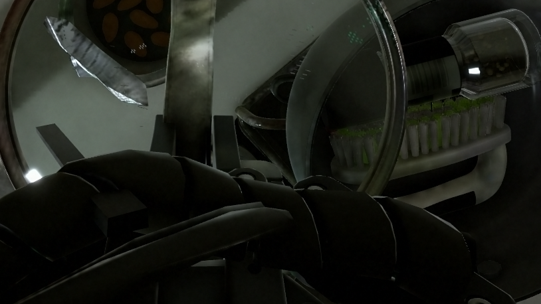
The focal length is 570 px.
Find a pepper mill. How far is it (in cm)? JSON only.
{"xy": [489, 60], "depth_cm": 29.9}
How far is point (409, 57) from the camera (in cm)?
31.0
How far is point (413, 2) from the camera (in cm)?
25.5
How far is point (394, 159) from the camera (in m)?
0.232
